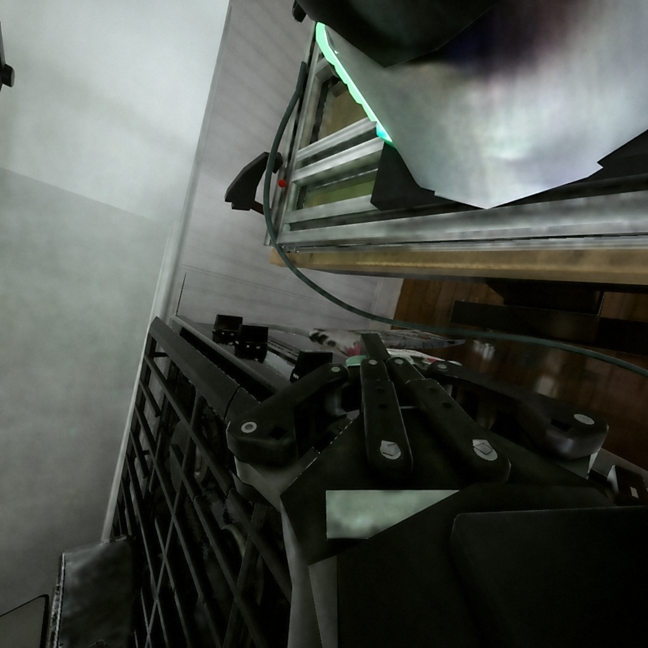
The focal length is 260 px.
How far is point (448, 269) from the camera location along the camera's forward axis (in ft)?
0.667

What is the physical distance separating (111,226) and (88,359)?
26.6 centimetres

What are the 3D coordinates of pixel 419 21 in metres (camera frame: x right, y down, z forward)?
(0.027, -0.087, 0.075)

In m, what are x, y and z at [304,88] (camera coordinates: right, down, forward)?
(-0.025, -0.294, 0.324)

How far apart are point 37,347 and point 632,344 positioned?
1254 mm

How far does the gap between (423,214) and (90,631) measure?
1.879 feet

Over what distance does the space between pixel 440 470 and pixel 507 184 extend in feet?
0.440

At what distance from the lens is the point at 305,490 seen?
0.067 m

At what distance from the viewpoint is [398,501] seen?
0.061 m

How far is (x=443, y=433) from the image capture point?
78mm

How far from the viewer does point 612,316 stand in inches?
28.06

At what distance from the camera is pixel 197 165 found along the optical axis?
22.15 inches

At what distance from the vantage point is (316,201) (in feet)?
1.081

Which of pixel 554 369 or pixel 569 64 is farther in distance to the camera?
pixel 554 369

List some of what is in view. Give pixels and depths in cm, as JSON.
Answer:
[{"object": "small black block", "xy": [249, 342], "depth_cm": 40.4}, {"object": "stove grate", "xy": [209, 384], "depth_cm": 27.1}]

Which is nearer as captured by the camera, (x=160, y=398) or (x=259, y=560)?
(x=259, y=560)

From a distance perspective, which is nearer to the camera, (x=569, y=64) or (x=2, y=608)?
(x=569, y=64)

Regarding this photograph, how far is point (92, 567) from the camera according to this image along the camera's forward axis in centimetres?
33.7
